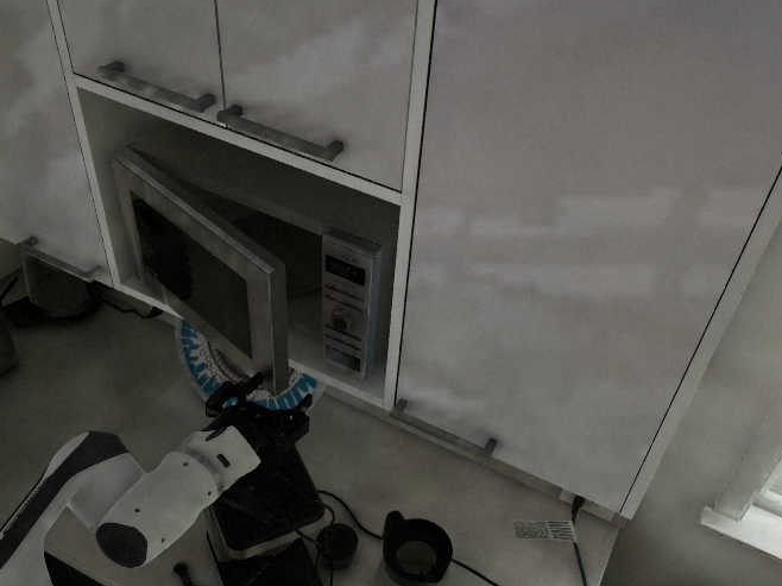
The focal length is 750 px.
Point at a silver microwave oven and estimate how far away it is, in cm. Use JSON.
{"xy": [358, 258], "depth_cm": 107.9}
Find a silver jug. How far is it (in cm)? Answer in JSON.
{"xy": [410, 550], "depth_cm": 154.8}
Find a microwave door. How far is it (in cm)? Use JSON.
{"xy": [170, 250], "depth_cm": 119.1}
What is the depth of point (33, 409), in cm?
176.2
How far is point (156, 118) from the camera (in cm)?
128.8
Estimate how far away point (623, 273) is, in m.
0.890
